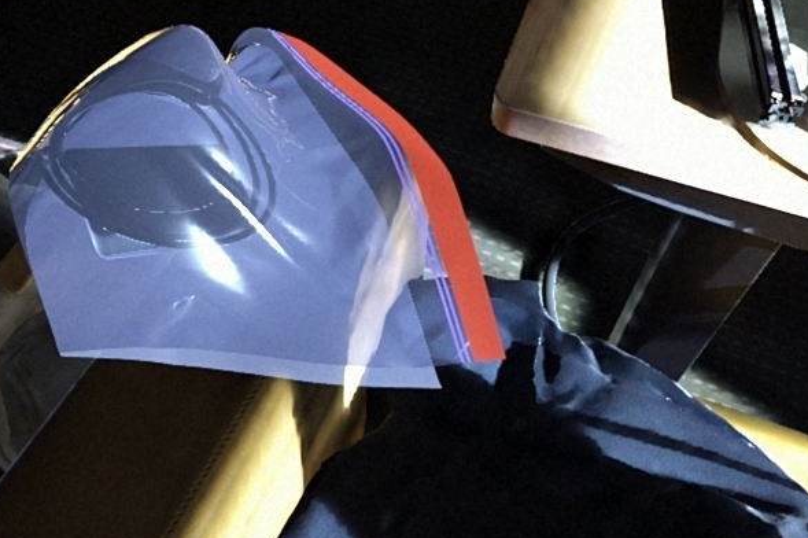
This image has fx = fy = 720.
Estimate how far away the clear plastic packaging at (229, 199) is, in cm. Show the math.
Actual size: about 21.0 cm
Edges: (8, 177), (467, 223)
Size in pixels = sqrt((467 - 8)^2 + (223 - 177)^2) = 461 px
Depth = focal length * actual size / size in pixels = 720 * 21.0 / 461 = 32.8 cm
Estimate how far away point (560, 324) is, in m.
1.24
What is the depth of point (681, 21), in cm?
52.3
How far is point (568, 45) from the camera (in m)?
0.49
